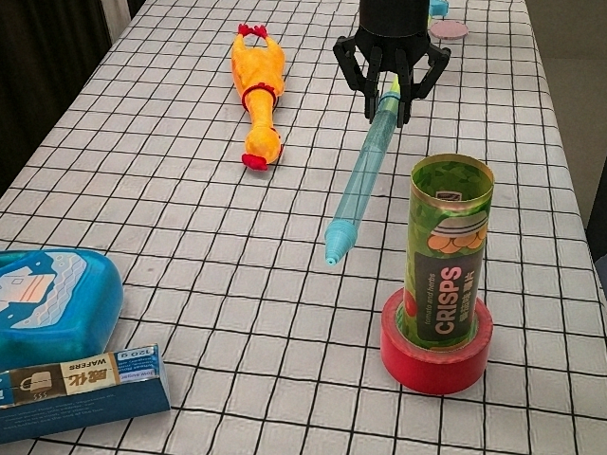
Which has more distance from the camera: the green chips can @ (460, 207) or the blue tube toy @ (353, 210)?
the blue tube toy
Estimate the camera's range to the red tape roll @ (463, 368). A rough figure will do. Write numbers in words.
twenty-four inches
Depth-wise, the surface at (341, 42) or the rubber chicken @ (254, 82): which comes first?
the surface at (341, 42)
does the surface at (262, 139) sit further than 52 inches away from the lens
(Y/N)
N
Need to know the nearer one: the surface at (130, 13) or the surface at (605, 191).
the surface at (605, 191)
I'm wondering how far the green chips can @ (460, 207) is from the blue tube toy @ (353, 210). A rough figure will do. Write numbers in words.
seven inches
